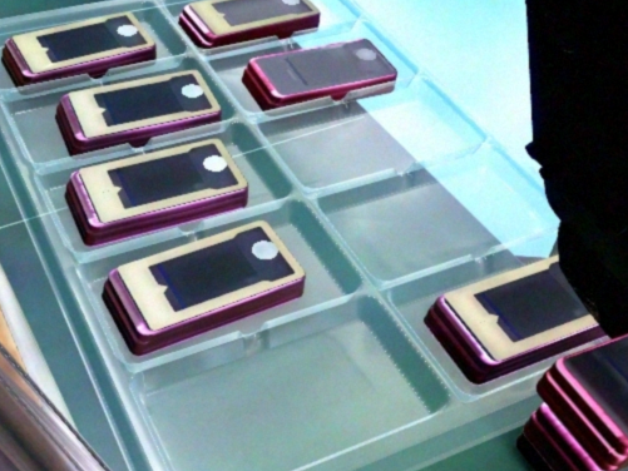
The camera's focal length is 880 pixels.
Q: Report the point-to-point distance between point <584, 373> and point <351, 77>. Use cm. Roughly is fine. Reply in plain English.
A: The distance is about 31 cm.
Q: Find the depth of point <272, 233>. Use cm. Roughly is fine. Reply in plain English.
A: About 52 cm from the camera.
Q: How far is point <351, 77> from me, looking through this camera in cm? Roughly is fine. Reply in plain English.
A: Close to 64 cm.
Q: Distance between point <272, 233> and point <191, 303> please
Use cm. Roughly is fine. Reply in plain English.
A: It's about 7 cm.
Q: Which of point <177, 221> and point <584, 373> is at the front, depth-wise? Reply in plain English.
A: That would be point <584, 373>.
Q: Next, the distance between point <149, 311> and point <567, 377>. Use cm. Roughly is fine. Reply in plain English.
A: The distance is about 21 cm.
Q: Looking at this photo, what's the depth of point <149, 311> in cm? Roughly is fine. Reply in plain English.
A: 46 cm, roughly.
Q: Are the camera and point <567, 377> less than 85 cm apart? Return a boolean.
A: True
